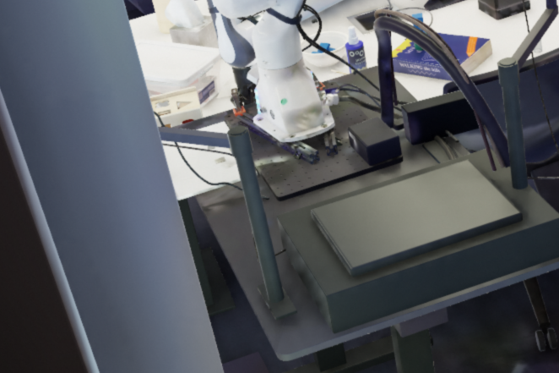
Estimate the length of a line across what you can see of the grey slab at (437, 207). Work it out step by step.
Real size ≈ 35.1 cm
Endpoints: (330, 244), (497, 188)
Size in pixels = √((497 − 330)² + (244 − 188)²) = 176 px
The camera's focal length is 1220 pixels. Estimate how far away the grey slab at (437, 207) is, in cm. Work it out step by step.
Depth = focal length × real size / size in pixels = 1220 × 35.1 / 176 = 243.3 cm
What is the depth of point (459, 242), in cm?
228.7
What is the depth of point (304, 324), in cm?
229.9
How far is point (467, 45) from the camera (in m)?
3.425
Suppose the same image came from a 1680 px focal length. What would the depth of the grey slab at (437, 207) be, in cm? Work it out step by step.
Depth = focal length × real size / size in pixels = 1680 × 35.1 / 176 = 335.0 cm
